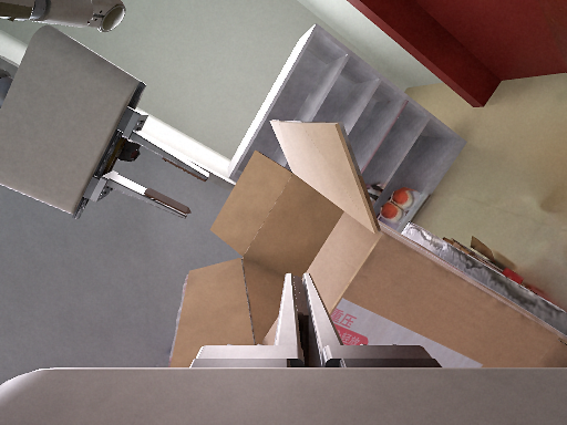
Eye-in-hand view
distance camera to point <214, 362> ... 7 cm
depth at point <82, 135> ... 29 cm
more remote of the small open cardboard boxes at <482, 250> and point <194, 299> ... the small open cardboard boxes at <482, 250>
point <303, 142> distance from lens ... 26 cm
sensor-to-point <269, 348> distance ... 8 cm
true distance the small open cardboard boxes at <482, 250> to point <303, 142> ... 112 cm
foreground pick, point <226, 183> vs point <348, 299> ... point <348, 299>
